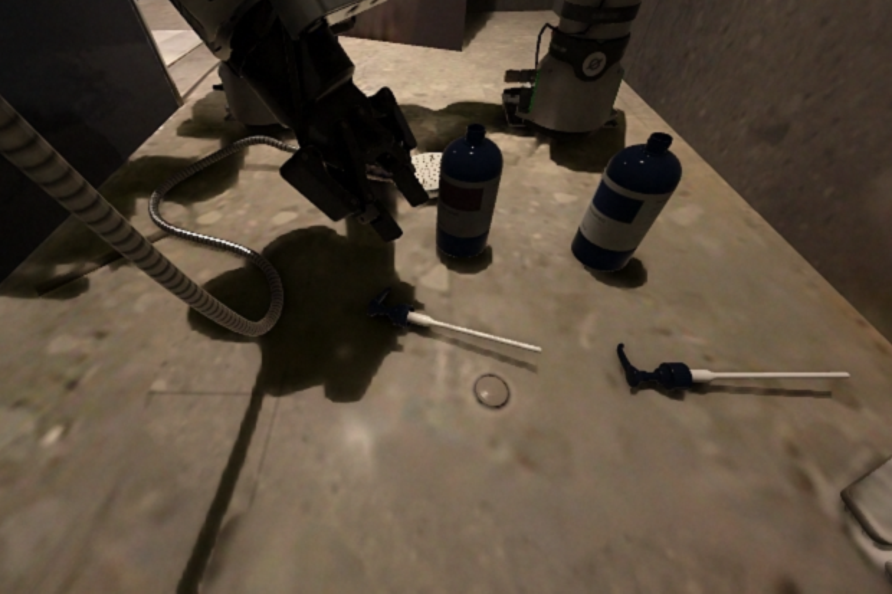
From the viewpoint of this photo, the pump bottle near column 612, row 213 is 0.396 m away.
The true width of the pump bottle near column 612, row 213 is 0.072 m.
